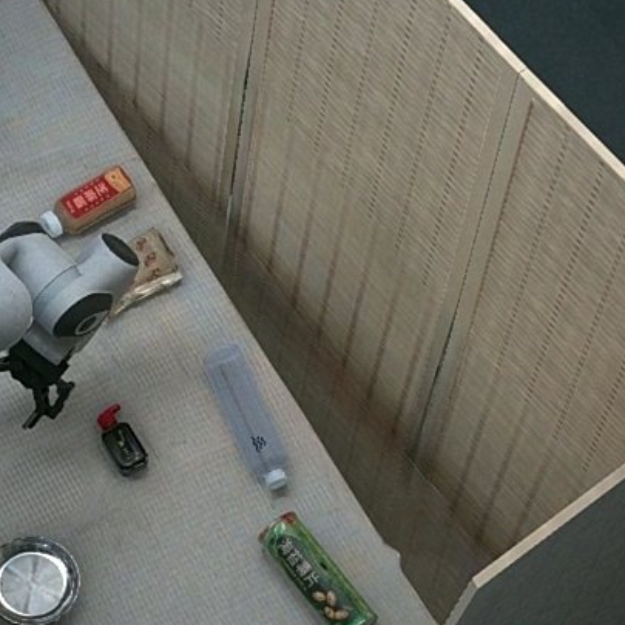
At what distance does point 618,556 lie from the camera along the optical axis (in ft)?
12.129

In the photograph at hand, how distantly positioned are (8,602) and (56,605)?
7.0cm

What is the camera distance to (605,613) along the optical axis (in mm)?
3951

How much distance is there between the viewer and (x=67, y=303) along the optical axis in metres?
3.940

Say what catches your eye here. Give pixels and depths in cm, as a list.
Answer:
- black bottle (114, 437): 427.2 cm
- green chips can (309, 557): 417.4 cm
- clear plastic water bottle (233, 392): 428.9 cm
- silver dish (42, 581): 415.4 cm
- brown bottle (110, 185): 442.4 cm

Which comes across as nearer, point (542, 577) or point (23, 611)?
point (542, 577)

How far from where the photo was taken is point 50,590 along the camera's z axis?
4.149 metres

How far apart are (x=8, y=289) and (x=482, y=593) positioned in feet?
2.725

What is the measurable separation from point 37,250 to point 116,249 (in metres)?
0.117

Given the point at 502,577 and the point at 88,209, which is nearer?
the point at 502,577

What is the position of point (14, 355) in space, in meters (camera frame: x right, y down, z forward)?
(-0.435, 0.063, 4.133)

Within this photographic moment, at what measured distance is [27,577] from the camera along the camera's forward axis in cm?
415.3

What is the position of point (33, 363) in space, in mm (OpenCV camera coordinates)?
(-400, 73, 4053)

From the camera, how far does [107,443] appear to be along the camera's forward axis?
14.002 ft

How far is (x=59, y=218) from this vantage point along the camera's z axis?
440.8cm

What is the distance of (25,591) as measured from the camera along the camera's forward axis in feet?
13.593

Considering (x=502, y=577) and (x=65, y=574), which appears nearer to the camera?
(x=502, y=577)

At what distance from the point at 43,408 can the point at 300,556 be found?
0.436 metres
